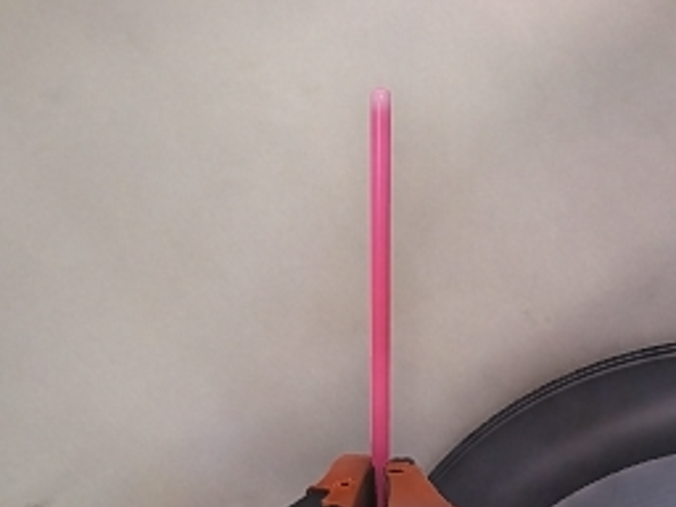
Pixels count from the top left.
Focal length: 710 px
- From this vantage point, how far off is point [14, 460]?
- Around 26.5 cm.
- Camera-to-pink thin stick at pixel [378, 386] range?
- Around 16.7 cm.
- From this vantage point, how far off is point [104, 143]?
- Around 23.4 cm.
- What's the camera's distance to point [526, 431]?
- Around 22.4 cm.
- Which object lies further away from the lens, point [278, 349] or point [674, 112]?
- Point [278, 349].
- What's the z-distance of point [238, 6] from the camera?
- Around 21.8 cm.
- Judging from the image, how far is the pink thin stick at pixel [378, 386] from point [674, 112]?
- Around 12.4 cm.
